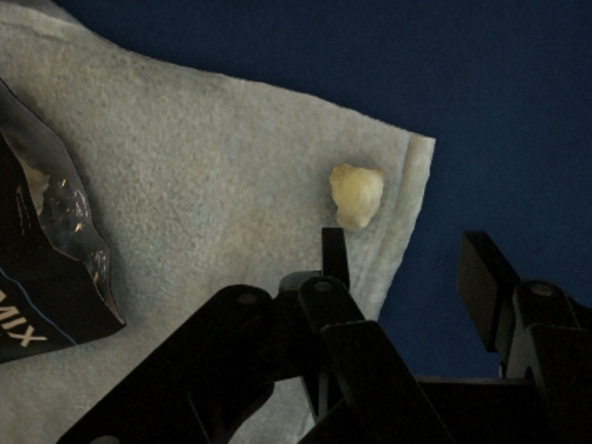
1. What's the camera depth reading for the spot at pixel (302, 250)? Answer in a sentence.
The spot at pixel (302, 250) is at a depth of 8.6 in.
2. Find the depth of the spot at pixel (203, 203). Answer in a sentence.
The camera sees the spot at pixel (203, 203) at a depth of 8.5 in.
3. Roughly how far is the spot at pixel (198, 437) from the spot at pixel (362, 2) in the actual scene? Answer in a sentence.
distance from the spot at pixel (198, 437) to the spot at pixel (362, 2) is roughly 6.3 in
